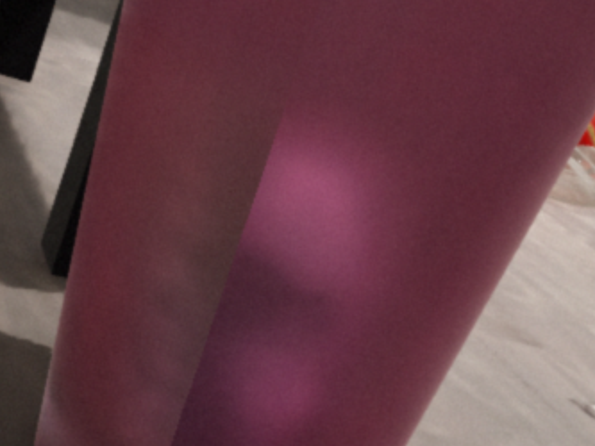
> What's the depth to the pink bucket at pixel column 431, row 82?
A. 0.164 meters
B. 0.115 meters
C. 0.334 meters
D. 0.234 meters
C. 0.334 meters
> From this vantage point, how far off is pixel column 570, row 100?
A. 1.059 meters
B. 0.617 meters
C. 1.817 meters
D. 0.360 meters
D. 0.360 meters
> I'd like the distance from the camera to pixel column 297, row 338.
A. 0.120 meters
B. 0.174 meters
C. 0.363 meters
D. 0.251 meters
C. 0.363 meters
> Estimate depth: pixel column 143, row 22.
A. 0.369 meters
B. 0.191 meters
A. 0.369 meters
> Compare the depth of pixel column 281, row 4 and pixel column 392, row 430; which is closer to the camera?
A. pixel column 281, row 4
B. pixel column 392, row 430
A. pixel column 281, row 4
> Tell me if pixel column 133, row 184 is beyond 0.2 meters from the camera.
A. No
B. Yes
B. Yes
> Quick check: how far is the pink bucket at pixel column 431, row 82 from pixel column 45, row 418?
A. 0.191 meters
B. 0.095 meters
A. 0.191 meters
